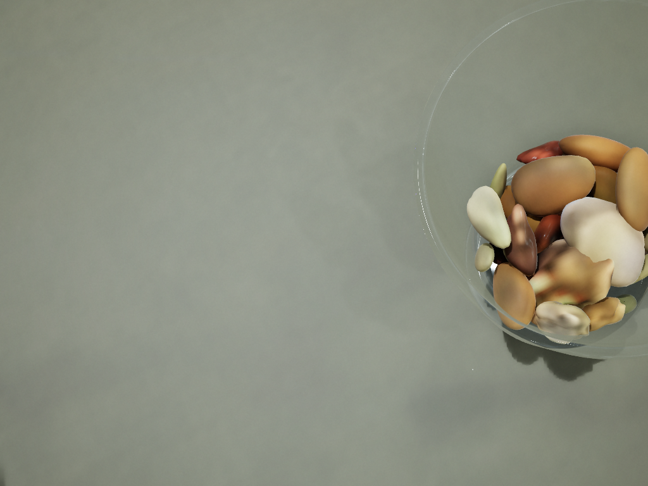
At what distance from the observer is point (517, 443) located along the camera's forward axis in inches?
11.64

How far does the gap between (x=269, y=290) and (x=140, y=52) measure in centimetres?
8.1

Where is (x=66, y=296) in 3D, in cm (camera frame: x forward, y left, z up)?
(31.5, 7.1, -1.5)

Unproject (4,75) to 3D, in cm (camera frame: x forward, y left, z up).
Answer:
(33.1, 9.3, 4.9)

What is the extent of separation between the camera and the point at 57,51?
33.2cm

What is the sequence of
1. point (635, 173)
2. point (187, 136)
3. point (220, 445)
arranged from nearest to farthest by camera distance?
point (635, 173) < point (220, 445) < point (187, 136)

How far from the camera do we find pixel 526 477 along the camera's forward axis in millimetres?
294

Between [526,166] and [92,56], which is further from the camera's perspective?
[92,56]

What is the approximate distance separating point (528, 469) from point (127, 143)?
5.60 inches

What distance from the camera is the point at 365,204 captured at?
0.314 meters

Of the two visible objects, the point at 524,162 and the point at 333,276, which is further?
the point at 333,276

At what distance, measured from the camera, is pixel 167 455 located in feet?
0.992

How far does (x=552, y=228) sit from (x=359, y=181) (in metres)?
0.061

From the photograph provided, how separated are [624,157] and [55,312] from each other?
15.7 cm

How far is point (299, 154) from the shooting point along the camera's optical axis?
319 millimetres

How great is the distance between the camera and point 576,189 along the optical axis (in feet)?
0.907

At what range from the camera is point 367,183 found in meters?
0.315
